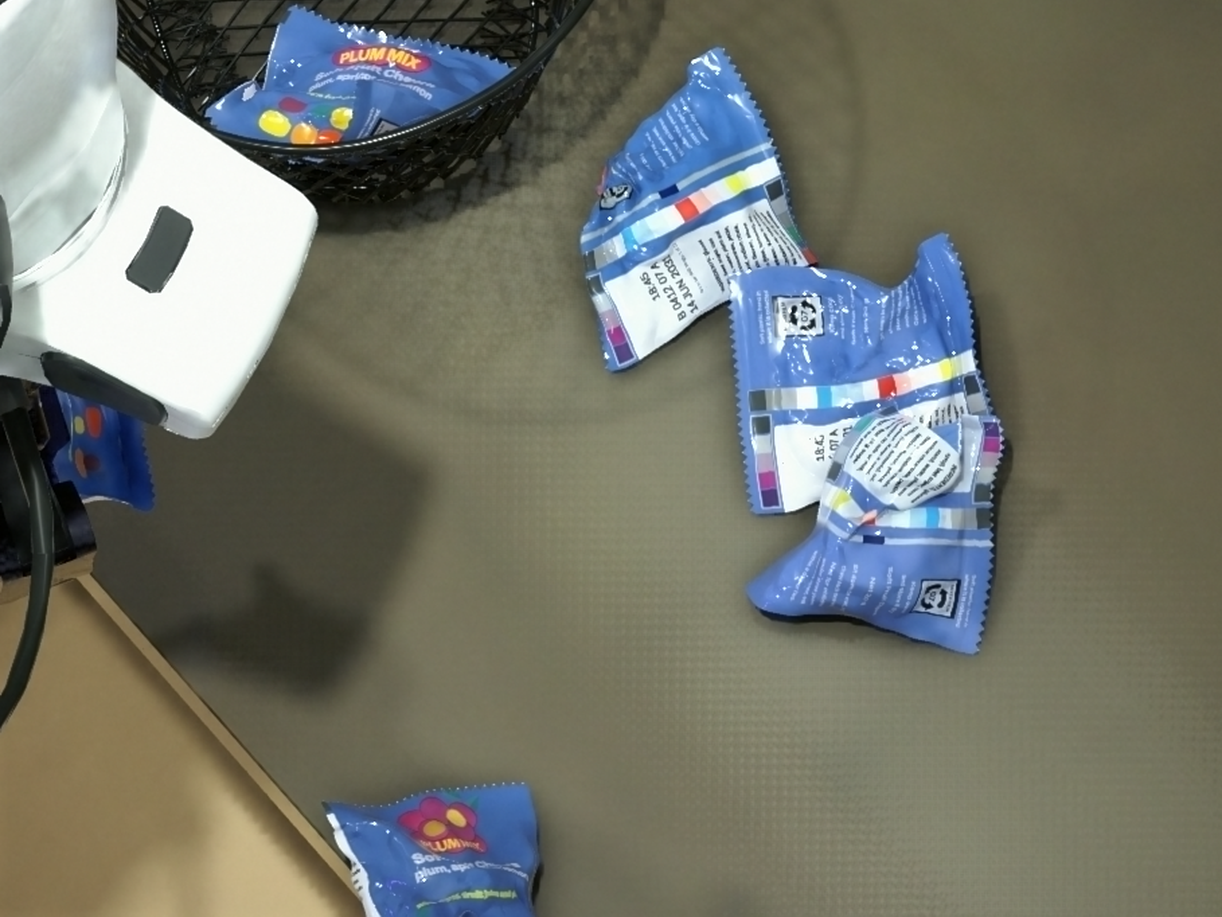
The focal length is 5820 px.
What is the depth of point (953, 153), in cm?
171.5
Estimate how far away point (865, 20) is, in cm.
172.7
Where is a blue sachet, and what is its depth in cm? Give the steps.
Pixel: (701, 225)
Edges: (582, 256), (775, 149)
Span in the image = √((775 - 582)² + (256 - 149)²) = 221 px
Real span ≈ 6.5 cm
Depth = focal length × real span / span in the image = 5820 × 6.5 / 221 = 171.2 cm
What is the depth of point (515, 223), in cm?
170.5
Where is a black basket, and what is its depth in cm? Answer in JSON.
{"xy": [492, 124], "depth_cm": 167.4}
